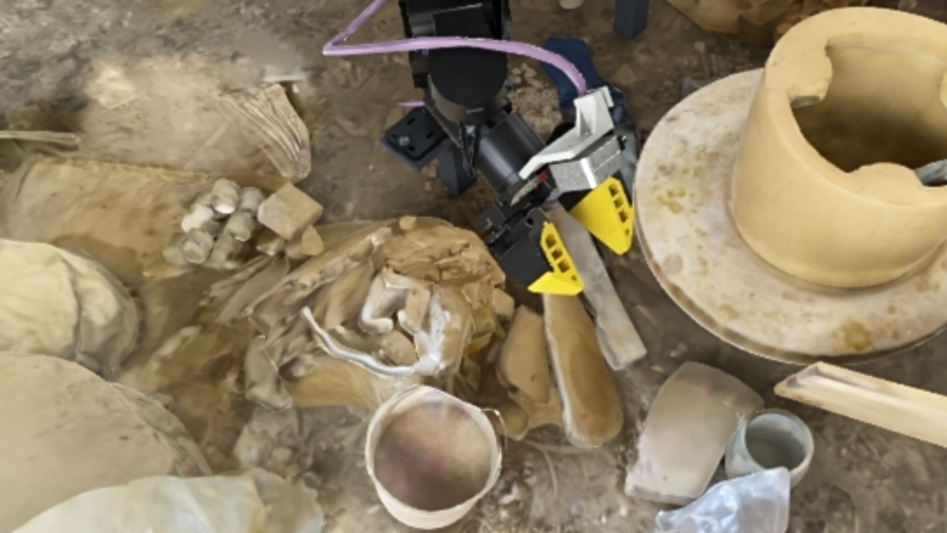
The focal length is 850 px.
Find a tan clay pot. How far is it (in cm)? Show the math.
Position in the image: (792, 175)
Edges: (830, 284), (919, 15)
Apparent size = sqrt((919 - 830)**2 + (284 - 15)**2) = 283 px
Actual size ~ 32.1 cm
Depth = focal length * actual size / apparent size = 850 * 32.1 / 283 = 96.4 cm
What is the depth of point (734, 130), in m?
1.18
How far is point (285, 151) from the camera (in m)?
1.47
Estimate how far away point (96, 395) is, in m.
1.04
